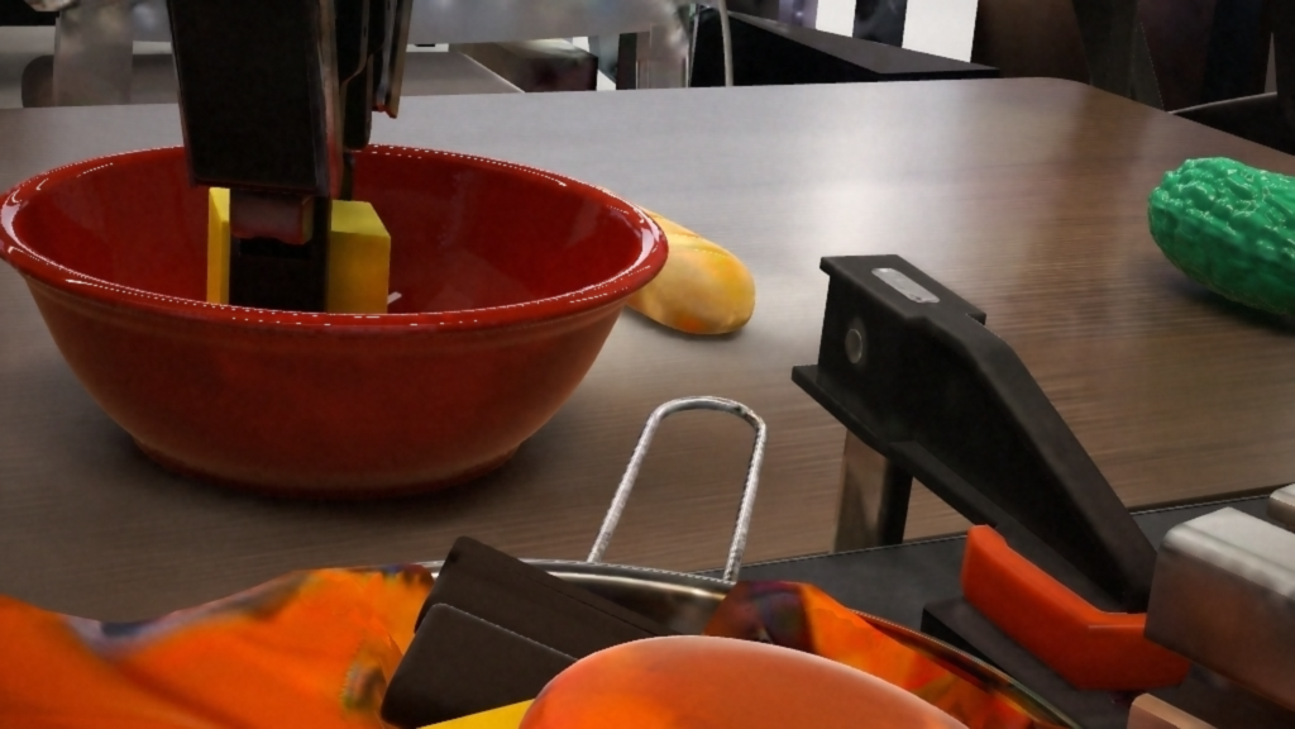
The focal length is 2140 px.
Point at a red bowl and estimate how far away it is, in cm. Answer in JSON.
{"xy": [557, 270], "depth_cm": 55.5}
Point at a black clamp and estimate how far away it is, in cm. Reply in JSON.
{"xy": [879, 343], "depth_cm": 37.2}
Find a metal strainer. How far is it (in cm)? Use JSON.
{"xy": [679, 613], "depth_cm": 30.2}
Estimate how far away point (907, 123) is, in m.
0.91
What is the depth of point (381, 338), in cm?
44.0
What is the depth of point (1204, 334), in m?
0.66
